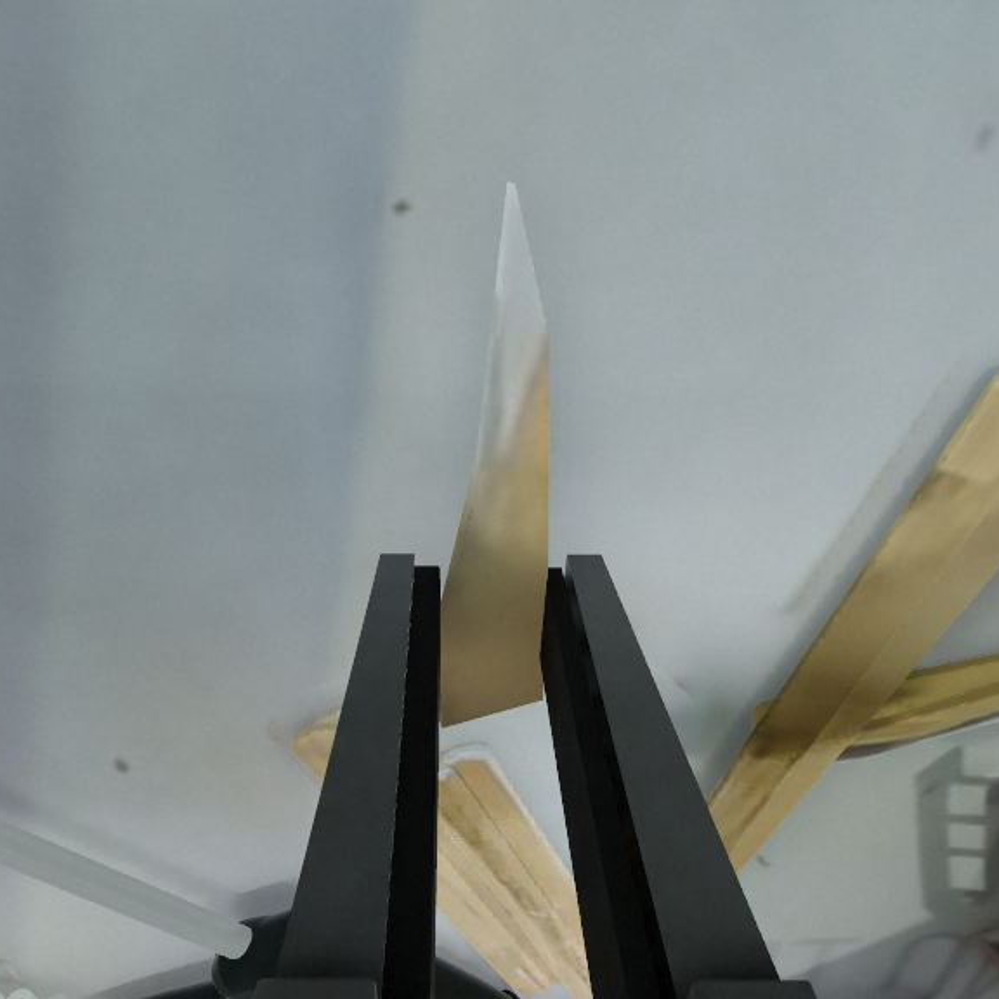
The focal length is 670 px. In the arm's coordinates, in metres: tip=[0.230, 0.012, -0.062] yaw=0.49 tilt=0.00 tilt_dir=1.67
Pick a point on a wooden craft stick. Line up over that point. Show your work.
Wooden craft stick: at (961, 717)
Going straight down, the gripper lands at: (479, 474)
Gap right in the image ≈ 0.097 m
Gap up in the image ≈ -0.053 m
Image right, in the arm's axes = (cos(yaw), sin(yaw)) = (cos(0.49), sin(0.49)) = (0.882, 0.471)
Image up, in the arm's axes = (-sin(yaw), cos(yaw)) = (-0.471, 0.882)
Move = gap right * image right + gap up * image up = 0.097 * (0.882, 0.471) + (-0.053) * (-0.471, 0.882) = (0.111, -0.001) m
New position = tip + move = (0.230, 0.012) + (0.111, -0.001) = (0.341, 0.011) m
Length of the move = sqrt(0.111^2 + (-0.001)^2) = 0.111 m
Lined up already (within 0.02 m)? 0.111 >= 0.02, so no
